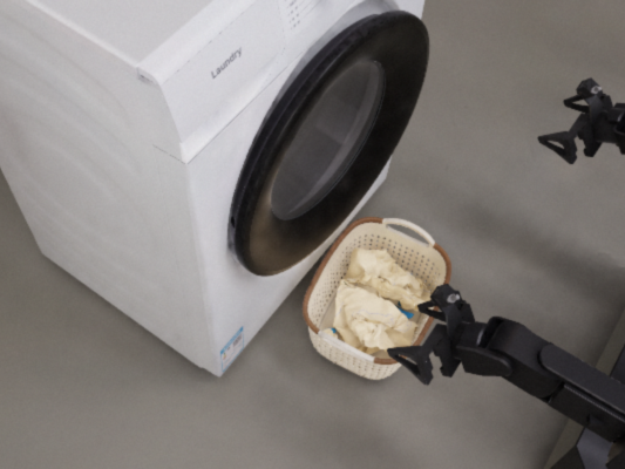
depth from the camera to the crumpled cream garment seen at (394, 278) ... 1.59 meters
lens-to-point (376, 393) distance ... 1.57 meters
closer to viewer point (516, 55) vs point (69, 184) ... point (69, 184)
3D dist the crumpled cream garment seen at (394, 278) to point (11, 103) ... 0.79 meters
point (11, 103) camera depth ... 1.16 meters
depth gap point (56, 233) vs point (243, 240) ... 0.35 meters
